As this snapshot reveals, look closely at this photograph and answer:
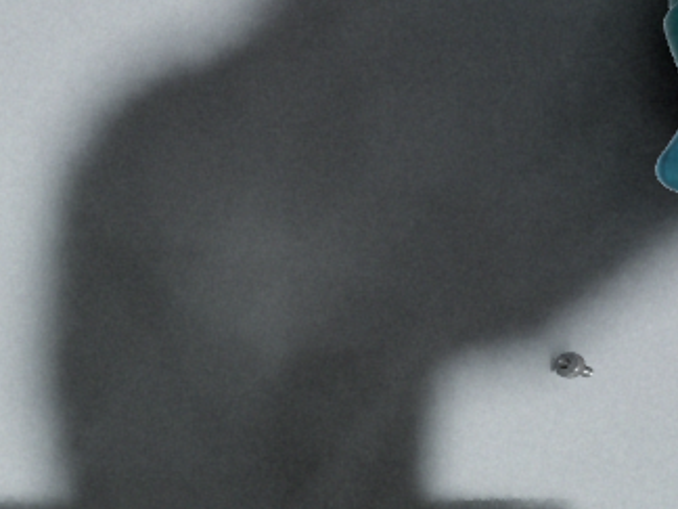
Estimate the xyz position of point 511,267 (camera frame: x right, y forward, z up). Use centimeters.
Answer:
(2.4, 7.4, -0.3)

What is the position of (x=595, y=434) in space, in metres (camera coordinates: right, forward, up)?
(0.040, 0.080, -0.031)

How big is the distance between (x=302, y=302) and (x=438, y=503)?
0.141 feet

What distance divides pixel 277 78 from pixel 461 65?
25 millimetres

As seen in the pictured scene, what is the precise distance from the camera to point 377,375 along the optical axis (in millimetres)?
70

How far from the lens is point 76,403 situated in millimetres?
58

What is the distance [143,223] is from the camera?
0.060 m

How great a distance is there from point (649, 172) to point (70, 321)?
89mm

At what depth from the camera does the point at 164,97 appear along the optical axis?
0.060 metres

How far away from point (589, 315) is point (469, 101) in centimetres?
3.8

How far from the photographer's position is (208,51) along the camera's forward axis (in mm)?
61

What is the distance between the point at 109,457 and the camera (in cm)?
6.0

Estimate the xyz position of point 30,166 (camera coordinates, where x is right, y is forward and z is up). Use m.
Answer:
(-0.045, 0.056, 0.013)

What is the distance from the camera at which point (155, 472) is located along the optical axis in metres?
0.062

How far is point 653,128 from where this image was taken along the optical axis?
7.7 centimetres

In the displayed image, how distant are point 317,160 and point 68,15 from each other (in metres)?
0.039

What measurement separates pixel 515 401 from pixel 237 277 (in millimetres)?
50

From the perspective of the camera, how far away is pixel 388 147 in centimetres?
6.8
